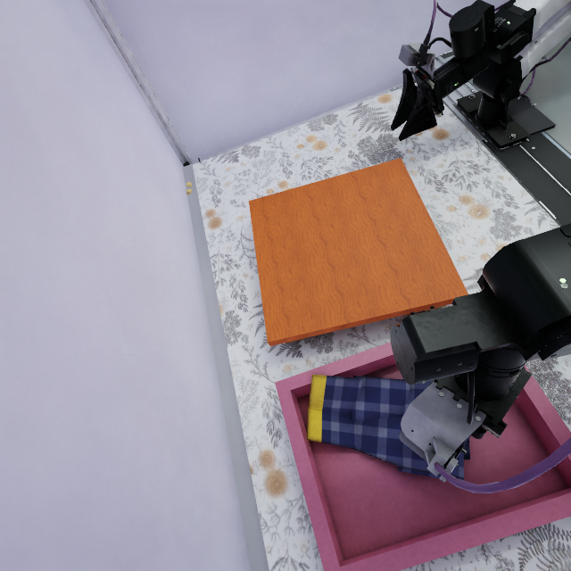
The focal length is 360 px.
From where the picture was taken, the board at (308, 245) is about 73.6 centimetres away.
The range from the camera to pixel (312, 200) is 79.6 centimetres.
Measured from the camera, the closer of pixel (475, 186) and pixel (191, 183) is pixel (475, 186).
The depth at pixel (489, 45) is 70.7 centimetres.
